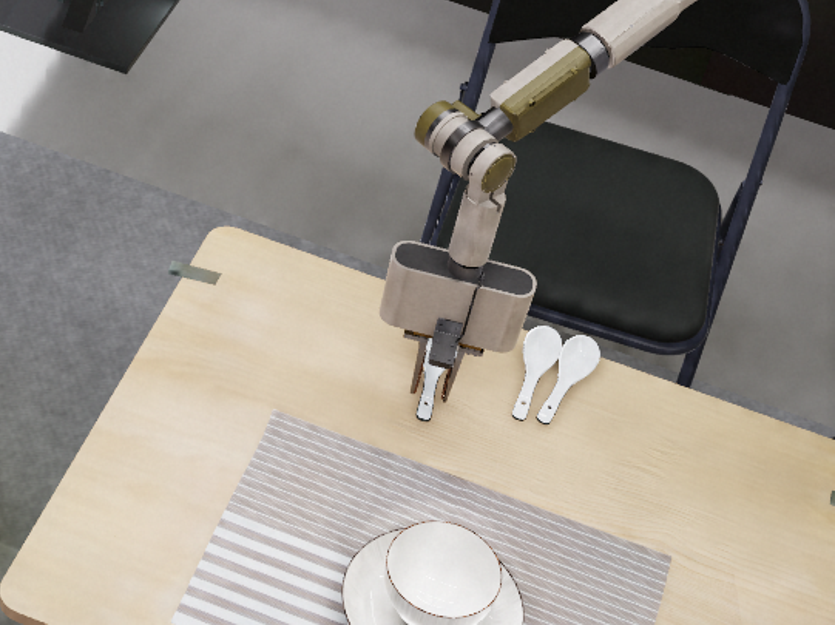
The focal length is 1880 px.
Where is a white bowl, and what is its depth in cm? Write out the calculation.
Location: (425, 567)
Edge pixels: (383, 572), (501, 572)
Apparent span = 501 − 383 = 118 px
Physical span ≈ 11.8 cm
Depth = focal length × physical span ÷ apparent span = 1880 × 11.8 ÷ 118 = 188.0 cm
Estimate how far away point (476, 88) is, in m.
2.617
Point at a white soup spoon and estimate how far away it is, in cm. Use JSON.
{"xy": [582, 346], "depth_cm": 214.9}
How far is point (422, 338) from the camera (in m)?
1.990
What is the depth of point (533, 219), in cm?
255.6
